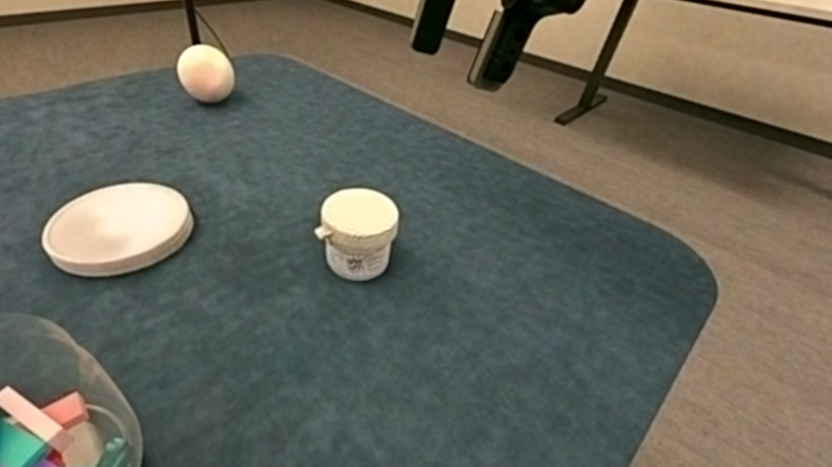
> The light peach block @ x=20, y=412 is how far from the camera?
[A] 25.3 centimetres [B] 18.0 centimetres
[B] 18.0 centimetres
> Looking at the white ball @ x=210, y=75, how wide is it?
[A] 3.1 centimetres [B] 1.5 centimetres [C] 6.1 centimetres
[C] 6.1 centimetres
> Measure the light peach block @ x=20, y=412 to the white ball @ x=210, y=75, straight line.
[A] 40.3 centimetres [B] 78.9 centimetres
[A] 40.3 centimetres
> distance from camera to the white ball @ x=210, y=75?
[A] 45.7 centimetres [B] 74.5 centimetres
[A] 45.7 centimetres
